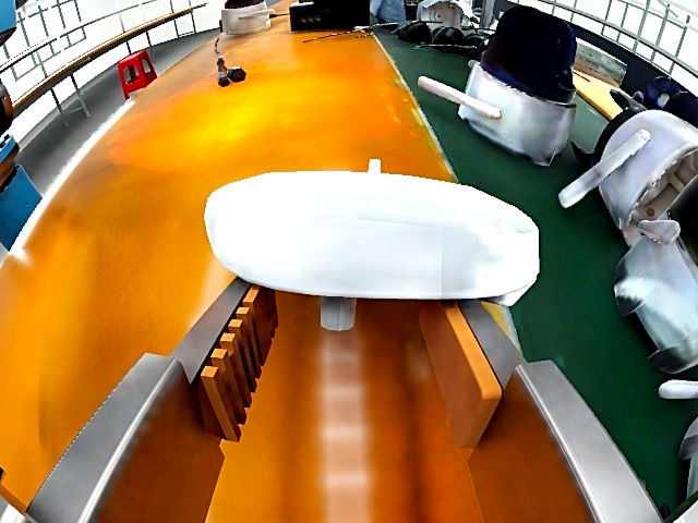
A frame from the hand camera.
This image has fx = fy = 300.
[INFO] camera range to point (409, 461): 101 mm
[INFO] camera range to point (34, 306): 134 mm
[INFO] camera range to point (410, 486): 94 mm
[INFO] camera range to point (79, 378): 111 mm
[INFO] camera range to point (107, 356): 121 mm
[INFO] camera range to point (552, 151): 232 mm
